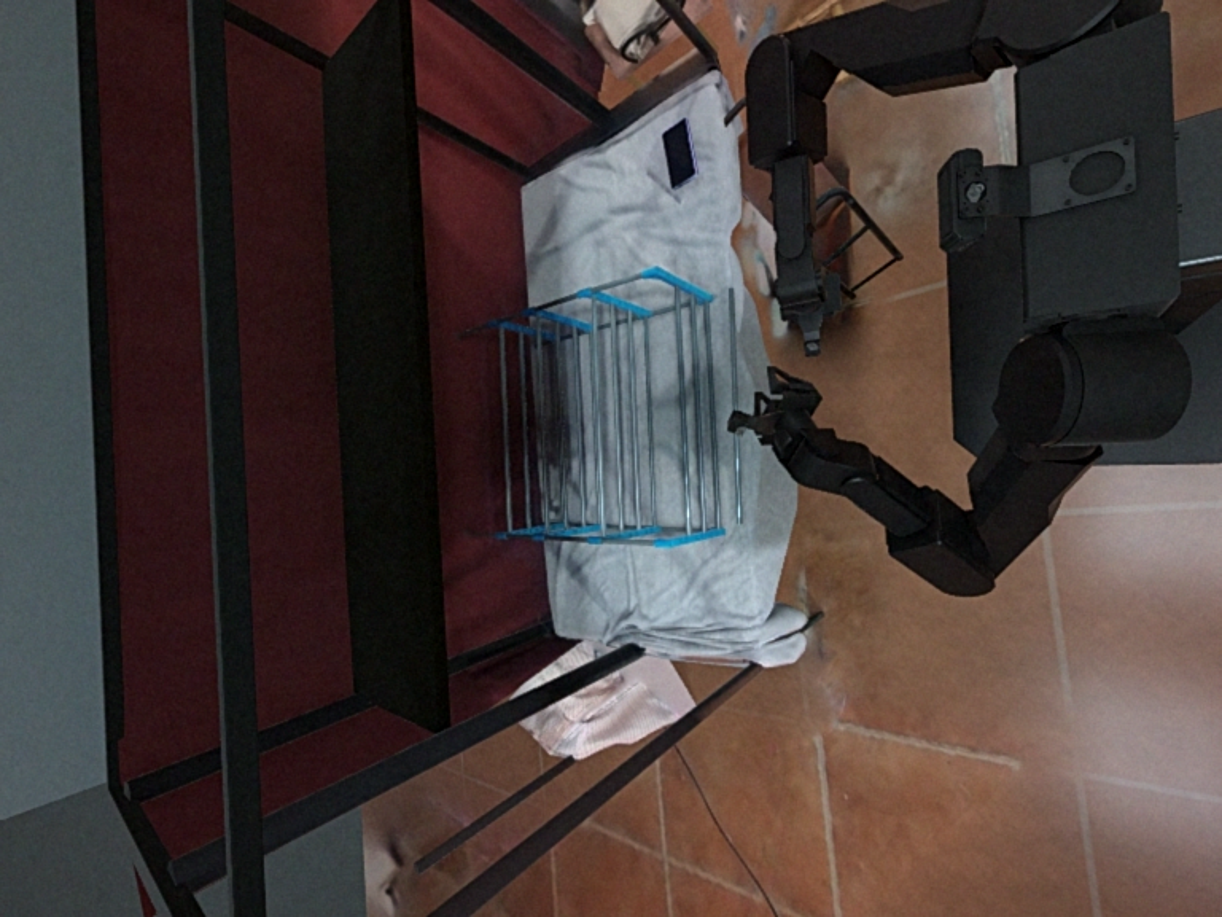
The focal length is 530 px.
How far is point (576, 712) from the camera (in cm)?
155.1
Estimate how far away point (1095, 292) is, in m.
0.508
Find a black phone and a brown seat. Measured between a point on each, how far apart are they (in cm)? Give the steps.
Black phone: at (675, 137), depth ≈ 132.2 cm
Brown seat: at (828, 193), depth ≈ 113.5 cm
Difference in the image plane ≈ 38.5 cm
Depth difference = 132.2 - 113.5 = 18.7 cm
Total distance = sqrt(difference in the image plane^2 + depth difference^2) = sqrt(38.5^2 + 18.7^2) = 42.8 cm
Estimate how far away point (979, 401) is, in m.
1.123
